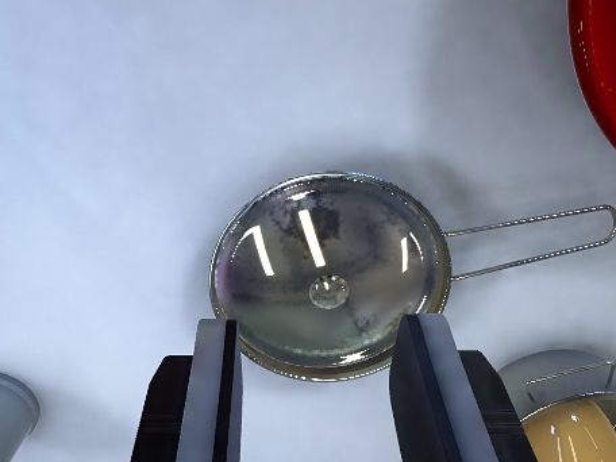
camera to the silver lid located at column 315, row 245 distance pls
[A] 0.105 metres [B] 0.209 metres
B
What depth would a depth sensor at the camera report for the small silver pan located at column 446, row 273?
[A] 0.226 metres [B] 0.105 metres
A
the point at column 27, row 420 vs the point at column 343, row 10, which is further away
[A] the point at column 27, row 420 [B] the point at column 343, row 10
A
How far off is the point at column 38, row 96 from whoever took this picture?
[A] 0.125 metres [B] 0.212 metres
B
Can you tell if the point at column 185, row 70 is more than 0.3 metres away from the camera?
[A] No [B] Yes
A
